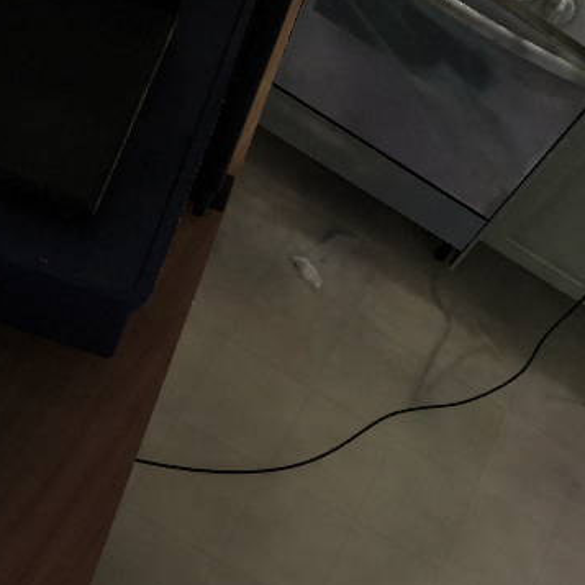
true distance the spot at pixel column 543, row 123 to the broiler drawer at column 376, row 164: 1.4 ft
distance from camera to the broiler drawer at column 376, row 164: 6.9 ft
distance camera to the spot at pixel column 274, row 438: 6.6 ft
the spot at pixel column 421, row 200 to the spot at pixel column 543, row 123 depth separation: 1.1 ft
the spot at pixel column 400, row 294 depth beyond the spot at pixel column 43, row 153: 4.6 ft
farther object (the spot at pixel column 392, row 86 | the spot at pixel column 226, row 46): the spot at pixel column 392, row 86
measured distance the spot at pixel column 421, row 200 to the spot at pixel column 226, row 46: 3.8 ft
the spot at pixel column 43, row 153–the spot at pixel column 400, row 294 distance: 4.9 ft
